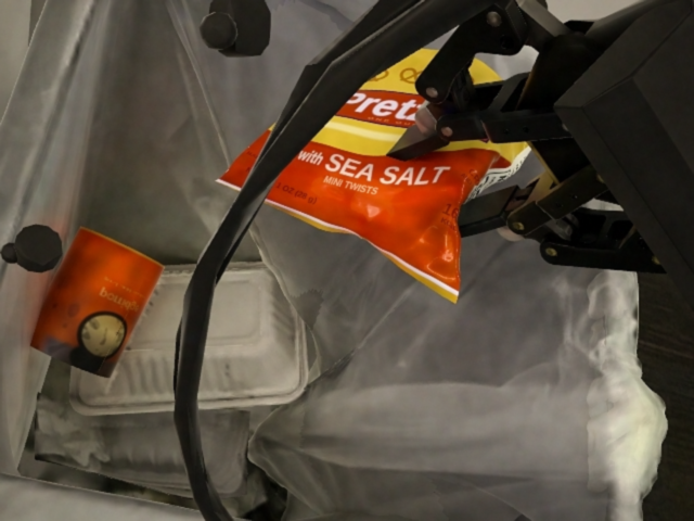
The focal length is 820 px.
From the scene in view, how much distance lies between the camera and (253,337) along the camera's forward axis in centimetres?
74.8

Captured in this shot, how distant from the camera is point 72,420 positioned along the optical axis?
800 mm

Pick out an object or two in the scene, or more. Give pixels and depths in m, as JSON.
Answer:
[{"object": "orange cylindrical container", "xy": [94, 341], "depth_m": 0.645}]

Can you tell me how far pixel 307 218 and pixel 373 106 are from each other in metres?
0.073

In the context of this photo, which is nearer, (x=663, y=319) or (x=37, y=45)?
(x=37, y=45)

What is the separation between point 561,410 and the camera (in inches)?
19.26

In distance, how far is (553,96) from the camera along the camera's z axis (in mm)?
306

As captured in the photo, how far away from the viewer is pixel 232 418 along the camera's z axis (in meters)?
0.854

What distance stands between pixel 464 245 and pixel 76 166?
294 mm

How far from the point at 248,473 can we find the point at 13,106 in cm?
61.1

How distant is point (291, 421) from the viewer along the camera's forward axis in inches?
31.04

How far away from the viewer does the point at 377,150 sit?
1.251 ft

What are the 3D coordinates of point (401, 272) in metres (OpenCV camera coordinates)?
(0.042, 0.010, 0.630)

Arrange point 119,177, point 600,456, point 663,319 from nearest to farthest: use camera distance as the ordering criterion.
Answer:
point 600,456, point 119,177, point 663,319

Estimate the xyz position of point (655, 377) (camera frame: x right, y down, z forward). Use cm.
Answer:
(53.6, 20.2, 141.6)

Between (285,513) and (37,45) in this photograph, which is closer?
(37,45)

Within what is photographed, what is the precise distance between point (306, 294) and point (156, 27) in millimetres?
271

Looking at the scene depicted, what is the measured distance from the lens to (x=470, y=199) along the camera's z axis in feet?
1.311
